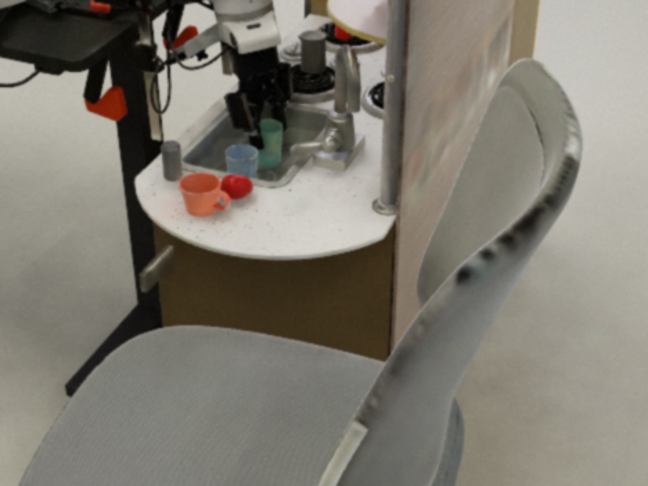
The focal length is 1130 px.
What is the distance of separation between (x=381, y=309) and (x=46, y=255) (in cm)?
106.4

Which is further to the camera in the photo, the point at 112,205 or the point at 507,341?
the point at 112,205

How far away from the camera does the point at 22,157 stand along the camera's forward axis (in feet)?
9.210

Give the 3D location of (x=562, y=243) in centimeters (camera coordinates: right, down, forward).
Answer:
(53.4, 0.0, 250.1)

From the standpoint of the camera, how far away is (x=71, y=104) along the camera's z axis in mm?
3041

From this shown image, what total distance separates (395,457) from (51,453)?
1.521ft

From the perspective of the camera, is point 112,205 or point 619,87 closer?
point 112,205

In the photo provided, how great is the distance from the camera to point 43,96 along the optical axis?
3081mm

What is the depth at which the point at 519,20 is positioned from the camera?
6.889ft

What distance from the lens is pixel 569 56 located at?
3.320 meters

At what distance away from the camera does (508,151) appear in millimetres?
1167

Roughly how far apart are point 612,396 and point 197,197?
963mm

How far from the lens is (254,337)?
1502 millimetres

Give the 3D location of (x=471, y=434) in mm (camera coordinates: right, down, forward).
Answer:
(263, 340, 1999)

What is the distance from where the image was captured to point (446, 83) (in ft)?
5.332

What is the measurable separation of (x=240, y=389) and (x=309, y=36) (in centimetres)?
70.4

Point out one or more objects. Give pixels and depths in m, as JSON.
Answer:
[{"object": "chair", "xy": [211, 453], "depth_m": 1.306}, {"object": "orange-red cup", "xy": [195, 200], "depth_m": 1.532}, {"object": "tap spout", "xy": [351, 87], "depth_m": 1.539}, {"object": "tap lever", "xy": [302, 148], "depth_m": 1.646}, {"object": "grey cylinder", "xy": [315, 57], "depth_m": 1.868}]

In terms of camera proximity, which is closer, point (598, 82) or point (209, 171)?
point (209, 171)
